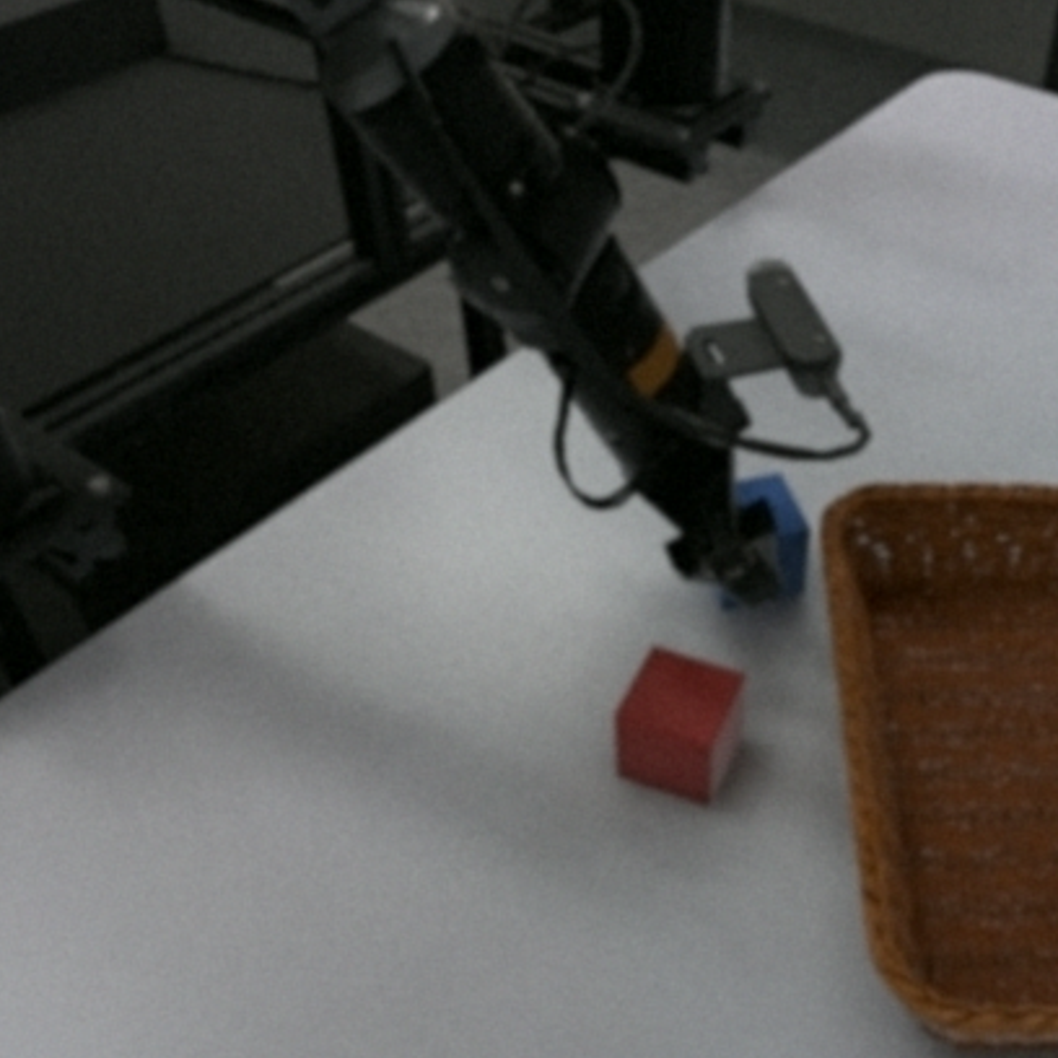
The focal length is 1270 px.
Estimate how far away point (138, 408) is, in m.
0.774
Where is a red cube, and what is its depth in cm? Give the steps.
Pixel: (691, 745)
Endpoints: (655, 790), (701, 659)
Span in the image = √((701 - 655)² + (790 - 659)²) = 139 px
Real span ≈ 6.5 cm
Depth = focal length · real span / span in the image = 1270 · 6.5 / 139 = 59.4 cm
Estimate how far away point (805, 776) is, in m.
0.610
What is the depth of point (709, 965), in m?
0.537
